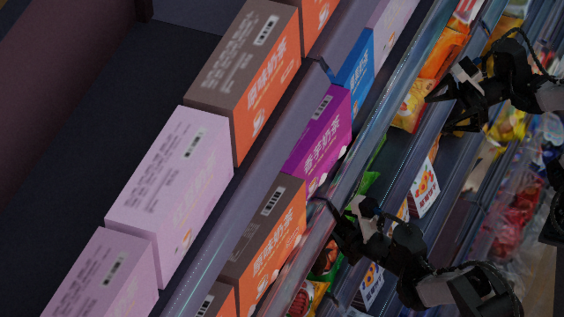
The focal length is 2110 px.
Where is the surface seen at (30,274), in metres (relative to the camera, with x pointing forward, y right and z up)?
(3.457, -0.412, -0.190)

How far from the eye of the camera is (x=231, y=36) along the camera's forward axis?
3.647 meters

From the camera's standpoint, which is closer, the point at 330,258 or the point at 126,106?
the point at 126,106

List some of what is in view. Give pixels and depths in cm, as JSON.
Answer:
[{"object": "pink box", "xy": [182, 203], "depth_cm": 340.2}]

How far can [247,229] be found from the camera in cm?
382.0

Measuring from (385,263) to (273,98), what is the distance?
54.0 cm

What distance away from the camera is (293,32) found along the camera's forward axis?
370.6 centimetres

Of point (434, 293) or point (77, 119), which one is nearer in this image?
point (77, 119)

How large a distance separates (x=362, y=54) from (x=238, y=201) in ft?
2.304

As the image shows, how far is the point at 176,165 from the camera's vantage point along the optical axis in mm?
3428

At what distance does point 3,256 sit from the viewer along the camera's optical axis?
11.445ft

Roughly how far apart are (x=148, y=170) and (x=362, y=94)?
35.34 inches

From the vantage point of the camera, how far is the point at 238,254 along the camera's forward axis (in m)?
3.776

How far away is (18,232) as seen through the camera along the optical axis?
11.571 feet

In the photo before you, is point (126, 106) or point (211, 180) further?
point (126, 106)

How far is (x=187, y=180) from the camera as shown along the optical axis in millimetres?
3402

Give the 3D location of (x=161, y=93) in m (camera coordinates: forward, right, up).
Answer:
(3.751, -0.214, 0.115)
